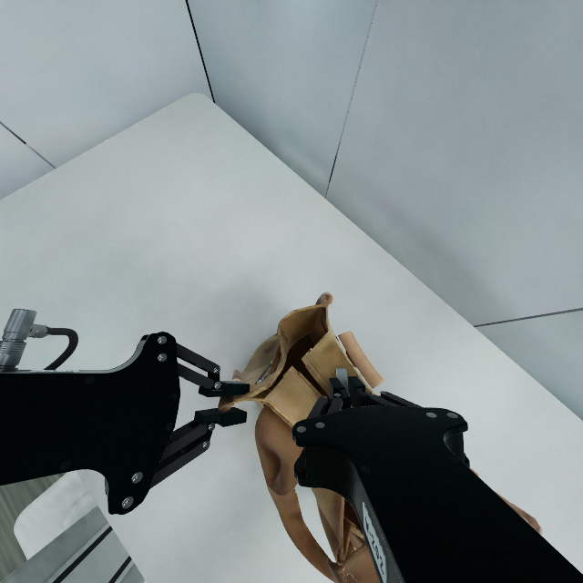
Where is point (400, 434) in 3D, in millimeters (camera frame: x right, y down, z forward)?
(51, 67, 105)

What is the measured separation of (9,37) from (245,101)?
36.8 cm

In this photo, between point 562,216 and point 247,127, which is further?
point 247,127

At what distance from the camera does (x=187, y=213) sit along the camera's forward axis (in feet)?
1.451

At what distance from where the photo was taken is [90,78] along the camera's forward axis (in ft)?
1.408

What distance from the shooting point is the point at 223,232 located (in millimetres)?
434

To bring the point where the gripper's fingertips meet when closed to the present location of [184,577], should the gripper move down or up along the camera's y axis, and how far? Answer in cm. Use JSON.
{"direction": "down", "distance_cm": 29.3}

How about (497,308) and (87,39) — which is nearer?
(497,308)

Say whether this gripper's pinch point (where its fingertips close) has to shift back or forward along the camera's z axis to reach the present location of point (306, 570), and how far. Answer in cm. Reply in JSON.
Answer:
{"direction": "forward", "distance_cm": 11.4}

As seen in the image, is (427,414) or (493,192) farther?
(493,192)

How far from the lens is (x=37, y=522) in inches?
24.90

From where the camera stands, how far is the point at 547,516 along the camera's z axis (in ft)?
1.070

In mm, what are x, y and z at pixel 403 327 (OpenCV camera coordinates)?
(197, 64, 396)

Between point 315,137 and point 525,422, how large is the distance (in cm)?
60.5

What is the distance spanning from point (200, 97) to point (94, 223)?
381 millimetres

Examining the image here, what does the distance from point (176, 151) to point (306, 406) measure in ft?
1.845

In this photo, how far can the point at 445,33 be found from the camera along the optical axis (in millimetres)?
213

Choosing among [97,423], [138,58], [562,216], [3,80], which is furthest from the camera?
[138,58]

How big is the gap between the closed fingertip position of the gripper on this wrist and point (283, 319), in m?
0.075

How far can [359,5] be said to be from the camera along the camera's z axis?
248 mm

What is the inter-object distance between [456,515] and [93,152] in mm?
718

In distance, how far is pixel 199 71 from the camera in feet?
1.733

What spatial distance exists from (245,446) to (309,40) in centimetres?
59.1

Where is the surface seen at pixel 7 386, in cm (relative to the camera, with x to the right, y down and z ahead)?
(-11.9, 4.0, 9.4)

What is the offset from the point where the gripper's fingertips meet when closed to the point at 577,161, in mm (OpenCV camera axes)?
(217, -196, 19)

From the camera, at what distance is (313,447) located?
105mm

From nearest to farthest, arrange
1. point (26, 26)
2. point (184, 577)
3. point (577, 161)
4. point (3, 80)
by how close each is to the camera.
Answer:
point (577, 161), point (184, 577), point (26, 26), point (3, 80)
